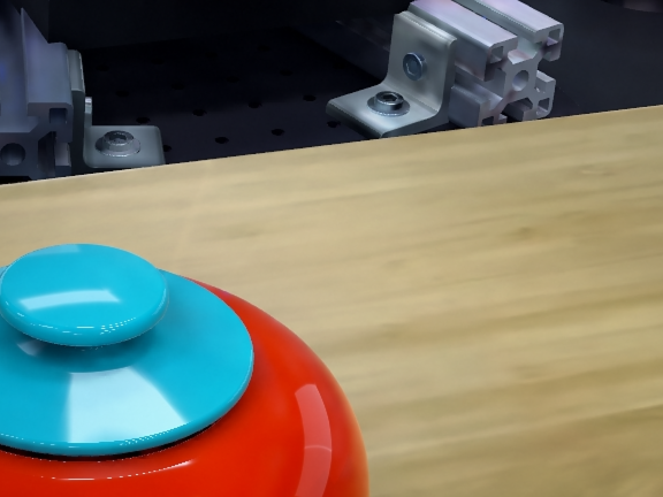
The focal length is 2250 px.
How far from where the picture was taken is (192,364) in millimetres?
362

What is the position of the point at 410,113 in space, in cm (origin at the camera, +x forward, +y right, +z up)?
(95.9, 3.4, 5.8)

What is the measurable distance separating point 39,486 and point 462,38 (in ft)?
2.045

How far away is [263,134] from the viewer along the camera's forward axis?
946mm

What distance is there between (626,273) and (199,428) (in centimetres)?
24.8

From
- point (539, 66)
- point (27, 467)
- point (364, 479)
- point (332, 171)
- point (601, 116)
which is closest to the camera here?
point (27, 467)

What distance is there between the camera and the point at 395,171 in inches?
24.30

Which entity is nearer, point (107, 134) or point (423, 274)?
point (423, 274)

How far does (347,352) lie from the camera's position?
537mm

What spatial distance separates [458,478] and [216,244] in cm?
11.1

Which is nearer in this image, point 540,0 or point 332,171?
point 332,171

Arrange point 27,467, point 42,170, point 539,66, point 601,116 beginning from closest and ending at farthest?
point 27,467 → point 601,116 → point 42,170 → point 539,66

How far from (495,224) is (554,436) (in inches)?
3.81

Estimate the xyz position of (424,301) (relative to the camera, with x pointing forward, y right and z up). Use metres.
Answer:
(0.559, 0.023, -0.013)

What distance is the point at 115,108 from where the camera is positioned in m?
0.955

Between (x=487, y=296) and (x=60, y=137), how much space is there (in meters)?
0.340

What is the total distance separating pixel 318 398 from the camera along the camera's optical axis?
37.2 cm

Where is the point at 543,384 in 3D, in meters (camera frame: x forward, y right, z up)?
(0.531, 0.050, -0.032)

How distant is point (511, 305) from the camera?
1.841 feet

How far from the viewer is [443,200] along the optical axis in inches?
23.83

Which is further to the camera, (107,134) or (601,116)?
(107,134)

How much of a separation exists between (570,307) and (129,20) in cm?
39.2

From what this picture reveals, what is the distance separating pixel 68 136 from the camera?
2.846 ft
